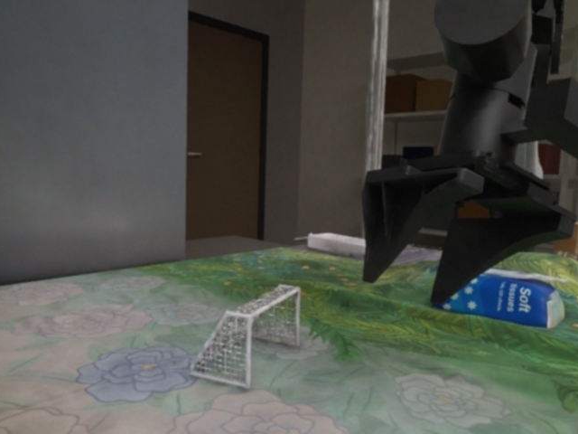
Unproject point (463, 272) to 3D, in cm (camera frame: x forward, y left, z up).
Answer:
(40.1, -14.4, -4.6)

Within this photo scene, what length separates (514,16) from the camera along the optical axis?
0.30m

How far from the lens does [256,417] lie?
0.36 meters

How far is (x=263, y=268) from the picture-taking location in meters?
0.89

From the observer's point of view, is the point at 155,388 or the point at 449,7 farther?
the point at 155,388

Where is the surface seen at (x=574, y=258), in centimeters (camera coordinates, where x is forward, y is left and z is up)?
(74.6, -43.9, -6.3)

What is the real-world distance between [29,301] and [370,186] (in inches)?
19.36

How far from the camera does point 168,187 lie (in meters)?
0.93

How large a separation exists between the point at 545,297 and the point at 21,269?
0.74 m

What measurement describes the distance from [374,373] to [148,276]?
474 mm

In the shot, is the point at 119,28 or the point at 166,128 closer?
the point at 119,28

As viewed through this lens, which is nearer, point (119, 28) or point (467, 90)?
point (467, 90)

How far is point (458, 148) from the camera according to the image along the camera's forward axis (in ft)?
1.17

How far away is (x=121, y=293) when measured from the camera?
685 mm

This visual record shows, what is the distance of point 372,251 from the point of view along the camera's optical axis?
1.249 feet

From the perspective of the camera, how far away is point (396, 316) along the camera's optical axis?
0.60 meters

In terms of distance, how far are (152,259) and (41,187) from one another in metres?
0.24
